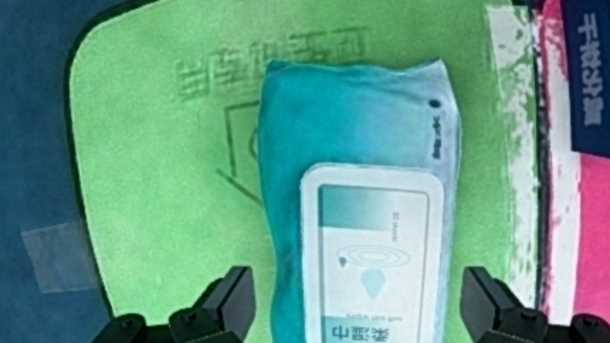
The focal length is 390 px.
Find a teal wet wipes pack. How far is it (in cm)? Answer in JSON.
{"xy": [396, 141], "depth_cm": 17.2}
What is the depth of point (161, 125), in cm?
20.3
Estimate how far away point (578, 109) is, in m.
0.193
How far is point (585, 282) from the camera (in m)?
0.236
